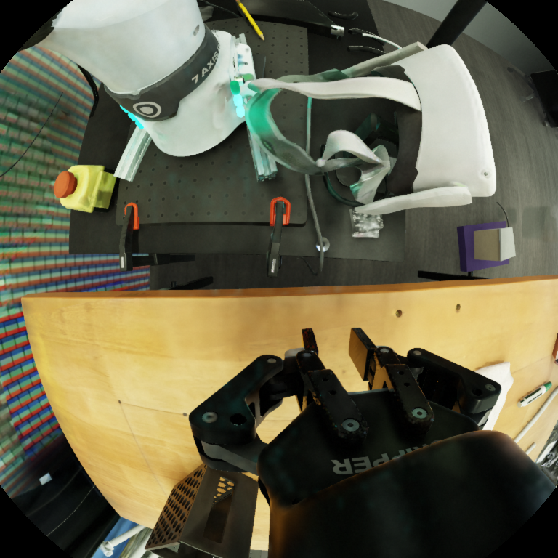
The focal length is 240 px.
### Can you tell how far the vr headset at (416, 78) is from the camera (m)? Tell me briefly.
Maybe 0.134 metres.

### How far back from the lens is the surface at (264, 245) (m)? Tell me briefly.
It's 0.334 metres away.

### Seen from the camera, which is farther off, the emergency stop button at (87, 183) or the surface at (409, 75)? Tell me briefly.
The emergency stop button at (87, 183) sits farther back.

### Which sits further from the lens, the surface at (461, 360) or the surface at (165, 230)? Tell me briefly.
The farther one is the surface at (165, 230).

### Need depth of the surface at (515, 325) from the camera. Use m. Tell me briefly.
0.214 metres from the camera.

### How far is the vr headset at (416, 78) away from the emergency stop button at (87, 183) (m)? Tell me briefly.
Around 0.440 metres, point to point.

### What depth would a depth sensor at the camera report for the surface at (184, 213) (m)? Tell me briefly.
It's about 0.320 metres away.

